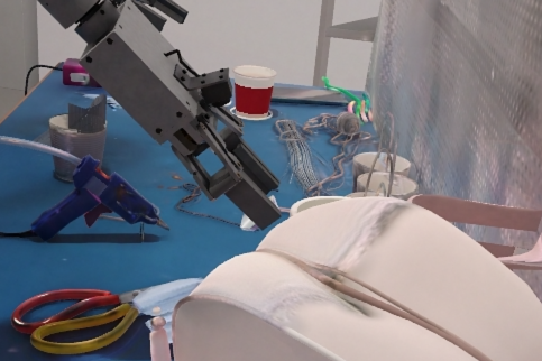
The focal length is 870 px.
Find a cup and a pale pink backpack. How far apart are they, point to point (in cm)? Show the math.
Cup: at (254, 105), depth ≈ 142.3 cm
Pale pink backpack: at (332, 357), depth ≈ 37.9 cm
Offset in the image plane ≈ 31.8 cm
Depth offset = 142.3 − 37.9 = 104.4 cm
Distance = √(offset in the image plane² + depth offset²) = √(31.8² + 104.4²) = 109.1 cm
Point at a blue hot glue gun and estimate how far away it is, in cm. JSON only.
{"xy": [132, 205], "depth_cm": 95.6}
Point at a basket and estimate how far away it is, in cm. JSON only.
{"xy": [360, 195], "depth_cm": 99.2}
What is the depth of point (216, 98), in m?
0.734
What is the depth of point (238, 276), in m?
0.441
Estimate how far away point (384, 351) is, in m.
0.382
